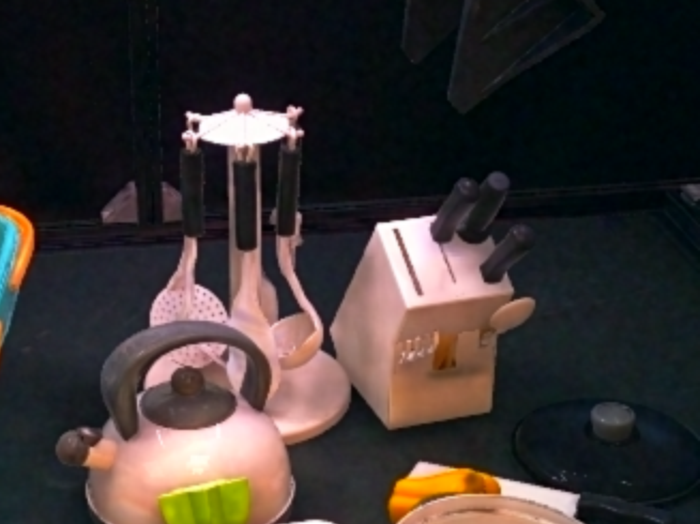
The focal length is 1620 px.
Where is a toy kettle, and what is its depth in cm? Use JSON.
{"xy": [116, 473], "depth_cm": 93.3}
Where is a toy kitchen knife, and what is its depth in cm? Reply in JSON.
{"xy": [463, 187], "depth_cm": 96.2}
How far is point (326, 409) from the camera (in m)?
1.05
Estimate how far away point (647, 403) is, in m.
1.07
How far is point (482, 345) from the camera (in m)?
1.03
